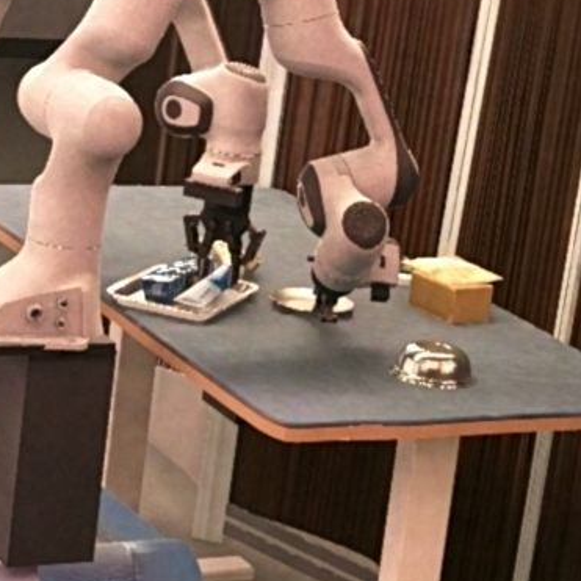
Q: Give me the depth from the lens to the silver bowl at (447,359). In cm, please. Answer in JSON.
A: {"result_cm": 384}
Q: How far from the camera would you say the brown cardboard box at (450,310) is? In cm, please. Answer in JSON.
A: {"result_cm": 419}
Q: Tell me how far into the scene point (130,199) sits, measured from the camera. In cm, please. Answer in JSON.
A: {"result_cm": 478}
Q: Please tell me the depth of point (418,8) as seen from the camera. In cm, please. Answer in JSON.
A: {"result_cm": 474}
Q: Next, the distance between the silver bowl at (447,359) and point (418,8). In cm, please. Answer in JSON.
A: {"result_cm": 108}
